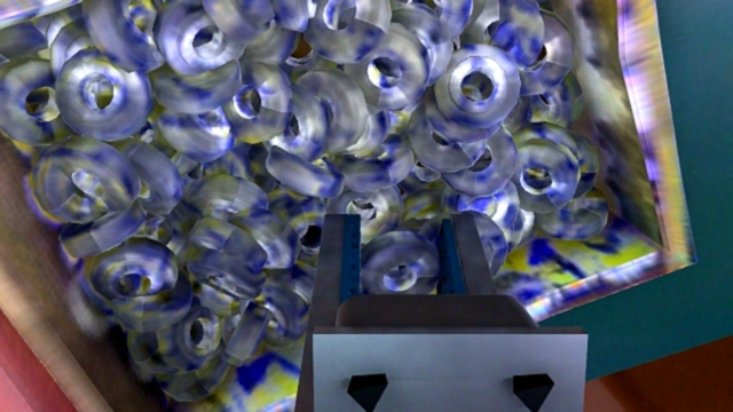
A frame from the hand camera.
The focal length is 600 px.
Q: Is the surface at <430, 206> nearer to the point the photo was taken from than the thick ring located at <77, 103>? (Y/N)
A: N.
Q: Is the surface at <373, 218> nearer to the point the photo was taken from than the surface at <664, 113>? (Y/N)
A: N.
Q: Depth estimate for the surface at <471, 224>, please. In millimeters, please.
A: 149 mm.
